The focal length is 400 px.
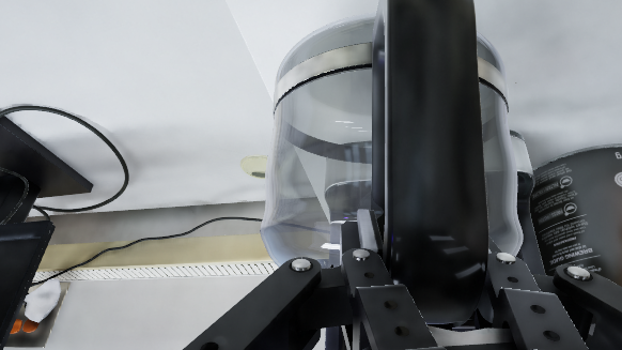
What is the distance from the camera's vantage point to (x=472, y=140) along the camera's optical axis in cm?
12.2

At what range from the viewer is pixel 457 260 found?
11.2 centimetres

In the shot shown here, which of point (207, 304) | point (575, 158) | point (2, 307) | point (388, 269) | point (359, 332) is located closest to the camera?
point (359, 332)

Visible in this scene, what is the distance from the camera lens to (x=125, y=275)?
78.5 centimetres

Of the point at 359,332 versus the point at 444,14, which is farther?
the point at 444,14

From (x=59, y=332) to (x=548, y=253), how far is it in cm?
85.6

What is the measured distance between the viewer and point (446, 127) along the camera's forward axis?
0.397ft

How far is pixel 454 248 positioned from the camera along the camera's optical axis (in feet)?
0.368

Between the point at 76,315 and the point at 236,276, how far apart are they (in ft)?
1.102

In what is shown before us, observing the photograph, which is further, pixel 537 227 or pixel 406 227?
pixel 537 227

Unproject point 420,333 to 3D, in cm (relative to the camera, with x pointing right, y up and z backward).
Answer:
(2.3, -3.2, -8.1)

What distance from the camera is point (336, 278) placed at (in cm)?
11.8

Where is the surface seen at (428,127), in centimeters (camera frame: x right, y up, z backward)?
(3.6, 1.4, -12.2)

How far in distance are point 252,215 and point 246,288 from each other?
5.98 inches

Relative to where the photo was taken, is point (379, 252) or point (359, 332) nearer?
point (359, 332)

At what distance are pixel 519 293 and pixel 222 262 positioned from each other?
0.653 metres

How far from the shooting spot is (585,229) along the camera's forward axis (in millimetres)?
360

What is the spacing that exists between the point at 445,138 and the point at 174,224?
0.822 meters

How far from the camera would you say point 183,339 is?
0.714 meters

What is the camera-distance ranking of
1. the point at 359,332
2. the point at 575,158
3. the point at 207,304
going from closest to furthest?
1. the point at 359,332
2. the point at 575,158
3. the point at 207,304

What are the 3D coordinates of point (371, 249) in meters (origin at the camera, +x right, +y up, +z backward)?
(0.020, -0.024, -0.128)

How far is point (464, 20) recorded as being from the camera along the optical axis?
134mm

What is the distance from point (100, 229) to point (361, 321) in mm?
949
